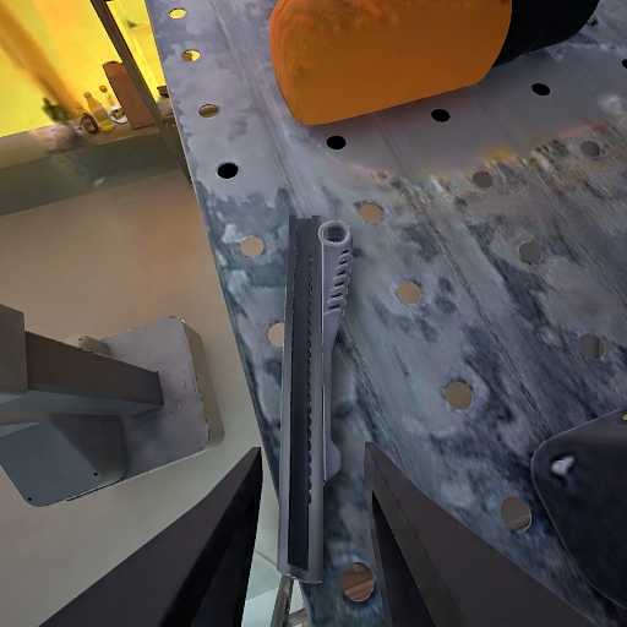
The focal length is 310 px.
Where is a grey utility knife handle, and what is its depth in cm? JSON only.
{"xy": [306, 381], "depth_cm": 13.3}
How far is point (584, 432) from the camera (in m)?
0.110
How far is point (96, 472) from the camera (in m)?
0.882
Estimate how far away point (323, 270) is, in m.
0.148
